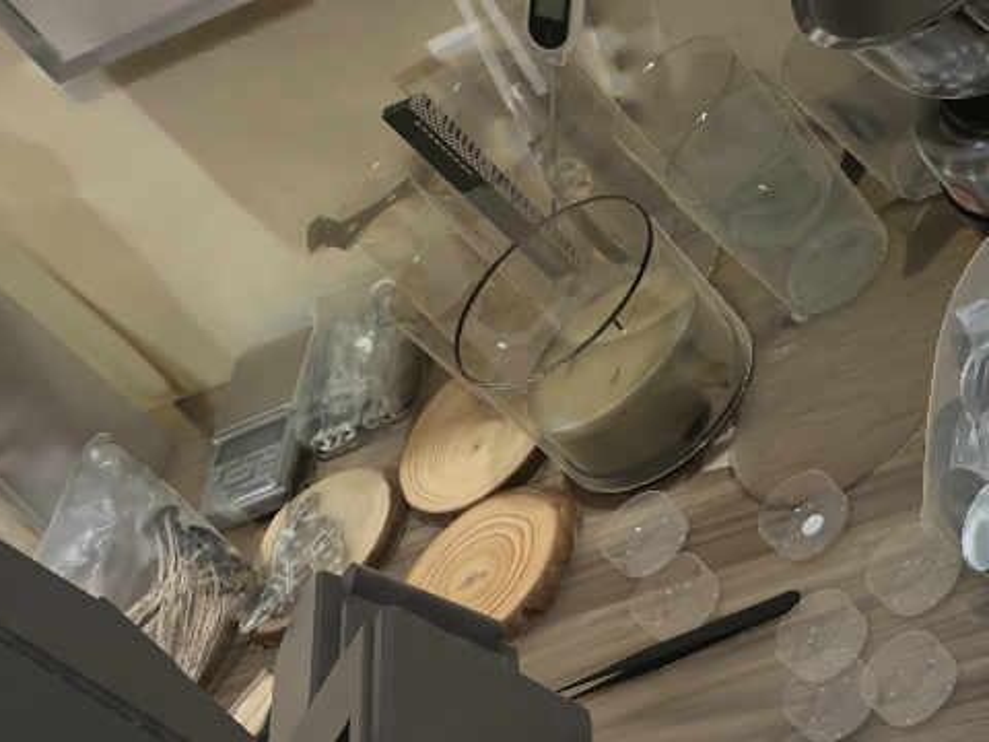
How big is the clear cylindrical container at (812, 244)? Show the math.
Actual span: about 10.2 cm
Edge pixels: (699, 119), (865, 285)
Span in the image = sqrt((865 - 699)^2 + (285 - 119)^2) = 235 px
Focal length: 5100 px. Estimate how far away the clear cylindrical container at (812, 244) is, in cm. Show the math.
Depth = focal length * actual span / span in the image = 5100 * 10.2 / 235 = 221.4 cm
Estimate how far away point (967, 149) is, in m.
2.11
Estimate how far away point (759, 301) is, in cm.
225.4
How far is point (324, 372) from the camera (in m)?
2.43
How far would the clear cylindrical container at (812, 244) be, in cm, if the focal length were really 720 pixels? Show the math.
Depth = focal length * actual span / span in the image = 720 * 10.2 / 235 = 31.3 cm
